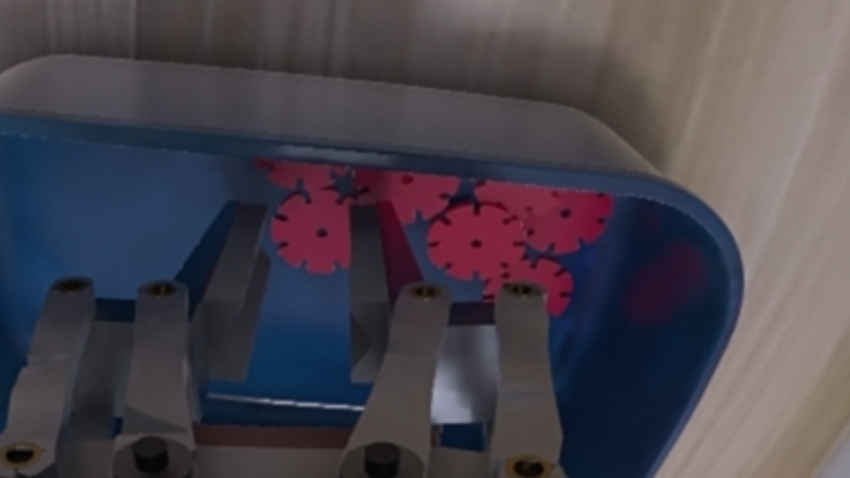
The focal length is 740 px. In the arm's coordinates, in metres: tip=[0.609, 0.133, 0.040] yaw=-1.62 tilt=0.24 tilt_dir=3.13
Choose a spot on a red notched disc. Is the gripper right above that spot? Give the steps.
Red notched disc: pixel (298, 232)
Spot straight below the gripper: (311, 192)
Gap right in the image ~ -0.004 m
Gap up in the image ~ -0.015 m
Image right, in the arm's axes = (cos(yaw), sin(yaw)) = (cos(-1.62), sin(-1.62)) = (-0.049, -0.999)
Image up, in the arm's axes = (-sin(yaw), cos(yaw)) = (0.999, -0.049)
Move = gap right * image right + gap up * image up = -0.004 * (-0.049, -0.999) + (-0.015) * (0.999, -0.049) = (-0.015, 0.005) m
Goal = tip + move = (0.609, 0.133) + (-0.015, 0.005) = (0.594, 0.138) m
Length of the move = sqrt((-0.015)**2 + 0.005**2) = 0.016 m
Lined up (within 0.02 m)? 0.016 < 0.02, so yes
